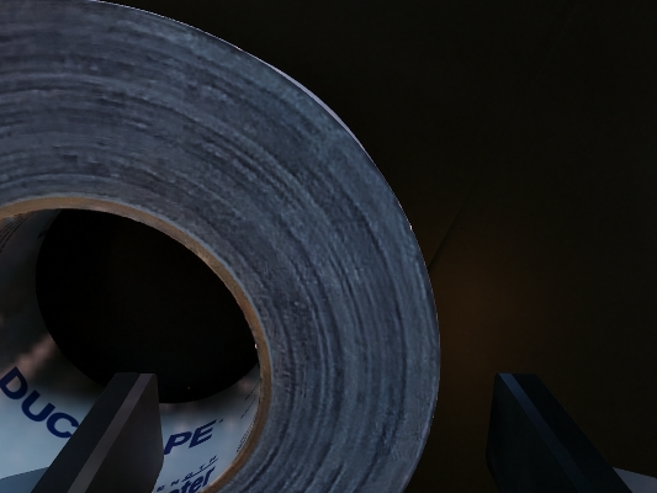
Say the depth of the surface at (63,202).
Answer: ~0.102 metres
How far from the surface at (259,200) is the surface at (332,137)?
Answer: ~0.019 metres
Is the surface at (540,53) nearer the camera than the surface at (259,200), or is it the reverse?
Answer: the surface at (259,200)
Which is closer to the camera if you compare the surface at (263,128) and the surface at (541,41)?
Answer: the surface at (263,128)
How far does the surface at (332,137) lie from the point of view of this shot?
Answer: ~0.099 metres
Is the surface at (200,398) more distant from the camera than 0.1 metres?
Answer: yes
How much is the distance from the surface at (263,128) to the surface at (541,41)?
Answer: ~0.086 metres
